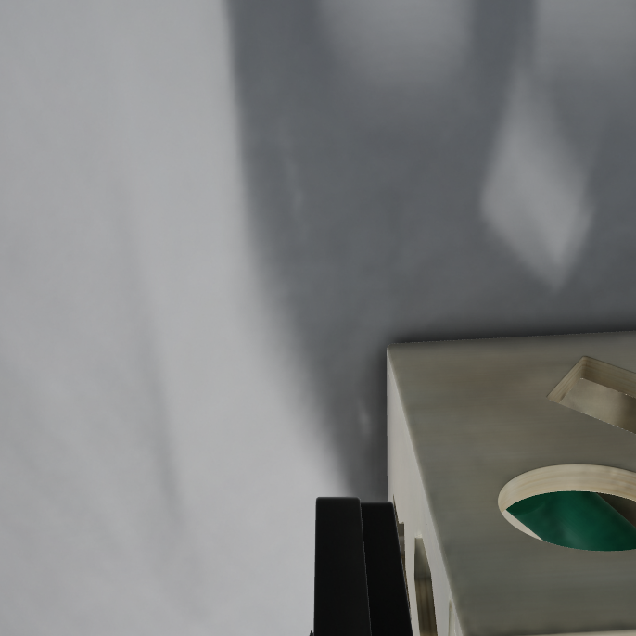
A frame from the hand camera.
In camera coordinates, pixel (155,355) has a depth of 27.7 cm.
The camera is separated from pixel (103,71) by 23.5 cm.
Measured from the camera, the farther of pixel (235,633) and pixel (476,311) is pixel (235,633).
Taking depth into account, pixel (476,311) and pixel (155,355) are 12.4 cm apart.
